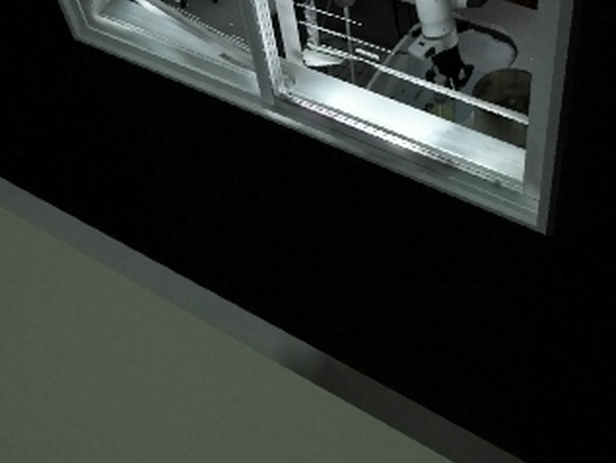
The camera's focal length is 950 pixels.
Query: Which is closest to the camera between the spot at column 166, row 107 and the spot at column 409, row 185? Reply in plain English.
Result: Looking at the spot at column 166, row 107 and the spot at column 409, row 185, what sits nearer the lens is the spot at column 409, row 185.
Query: how far between the spot at column 28, row 168 and the spot at column 84, row 115
[meters] Roughly is fine. Reply in plain English.
Result: The distance separating the spot at column 28, row 168 and the spot at column 84, row 115 is roughly 0.8 m.
Query: how far the spot at column 117, row 86 from the spot at column 230, row 125
[meters] Roughly is fine. Reply in plain English.
Result: The distance separating the spot at column 117, row 86 and the spot at column 230, row 125 is roughly 0.4 m.
Query: am i right that the spot at column 28, row 168 is further from camera than the spot at column 117, row 86
True or false?
Result: true
Query: How far from the camera would you say the spot at column 230, row 125 is (meters)? Roughly is fine. Reply in plain English.
Result: From the lens, the spot at column 230, row 125 is about 2.4 m away.
Query: What is the distance between the camera and the spot at column 84, row 115 (meters)? Roughly is fine. Reply in plain English.
Result: The image puts the spot at column 84, row 115 at a depth of 2.9 m.
Query: Along the viewing direction, how far away is the spot at column 449, row 76 (meters)? Roughly is fine. Reply in plain English.
Result: Looking through the camera, the spot at column 449, row 76 is about 2.6 m away.
